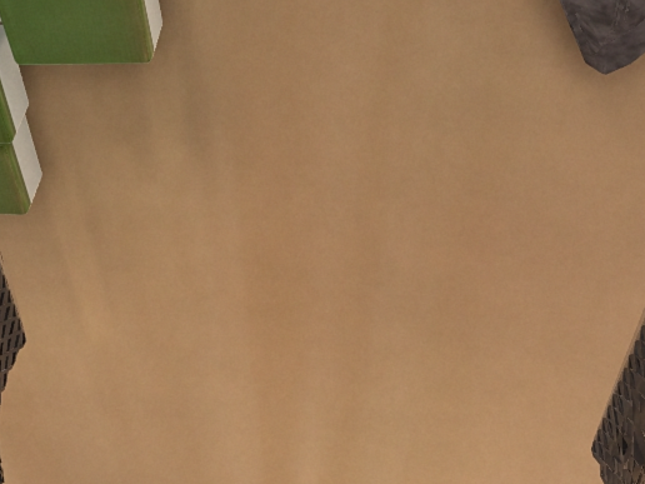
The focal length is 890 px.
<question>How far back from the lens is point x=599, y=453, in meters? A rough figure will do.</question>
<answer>0.13 meters</answer>
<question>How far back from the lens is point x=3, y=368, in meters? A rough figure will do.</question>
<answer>0.12 meters</answer>
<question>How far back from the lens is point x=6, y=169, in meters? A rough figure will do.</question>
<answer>0.25 meters</answer>
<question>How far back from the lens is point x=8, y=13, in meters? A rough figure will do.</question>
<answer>0.21 meters</answer>
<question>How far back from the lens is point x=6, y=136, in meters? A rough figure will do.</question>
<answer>0.24 meters</answer>
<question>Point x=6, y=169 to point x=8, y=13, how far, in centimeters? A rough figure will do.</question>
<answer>5 centimeters</answer>
